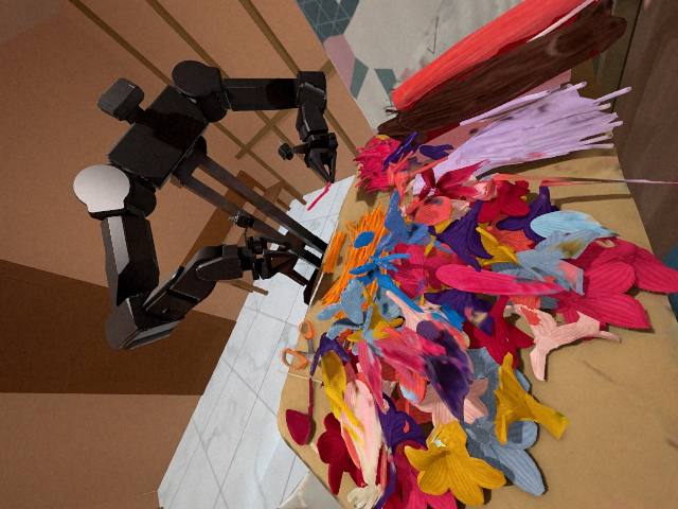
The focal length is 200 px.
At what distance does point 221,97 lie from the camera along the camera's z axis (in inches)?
24.69

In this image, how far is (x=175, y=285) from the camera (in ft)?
1.305

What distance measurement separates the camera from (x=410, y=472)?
26.6cm

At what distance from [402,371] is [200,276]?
0.402 meters

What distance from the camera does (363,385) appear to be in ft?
1.088

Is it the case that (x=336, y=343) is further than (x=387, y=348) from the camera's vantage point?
Yes

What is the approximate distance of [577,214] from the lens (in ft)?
0.917

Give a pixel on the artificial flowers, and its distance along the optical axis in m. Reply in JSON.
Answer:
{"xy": [458, 365], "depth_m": 0.250}

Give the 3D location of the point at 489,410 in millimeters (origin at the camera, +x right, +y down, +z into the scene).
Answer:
(203, 210, 269)

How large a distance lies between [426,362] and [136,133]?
840 mm

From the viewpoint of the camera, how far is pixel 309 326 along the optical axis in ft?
1.823

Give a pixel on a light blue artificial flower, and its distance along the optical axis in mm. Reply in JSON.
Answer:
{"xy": [357, 322], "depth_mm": 327}

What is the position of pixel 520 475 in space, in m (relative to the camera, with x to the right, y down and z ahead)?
(0.208, 0.253, 0.229)

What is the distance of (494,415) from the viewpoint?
0.864 ft

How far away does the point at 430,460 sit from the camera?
248 mm

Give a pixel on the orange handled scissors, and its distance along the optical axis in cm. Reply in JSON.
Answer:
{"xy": [305, 356], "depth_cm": 51.8}

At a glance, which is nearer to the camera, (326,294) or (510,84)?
(510,84)

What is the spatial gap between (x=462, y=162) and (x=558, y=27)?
0.198 m

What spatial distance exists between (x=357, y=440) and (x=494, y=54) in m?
0.681

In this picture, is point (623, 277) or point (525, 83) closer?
point (623, 277)

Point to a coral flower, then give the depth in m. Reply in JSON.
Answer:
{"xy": [438, 209], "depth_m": 0.335}
